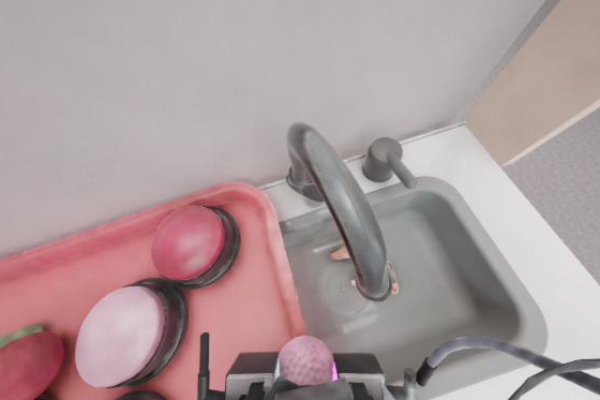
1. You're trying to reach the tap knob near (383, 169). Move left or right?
right
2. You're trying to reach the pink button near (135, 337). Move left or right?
left
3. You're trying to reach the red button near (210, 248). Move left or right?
left
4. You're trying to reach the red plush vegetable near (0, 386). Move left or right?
left
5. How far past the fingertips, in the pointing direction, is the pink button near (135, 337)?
2.1 centimetres
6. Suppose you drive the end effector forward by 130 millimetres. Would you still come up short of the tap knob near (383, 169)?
no
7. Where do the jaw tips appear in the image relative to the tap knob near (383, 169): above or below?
below
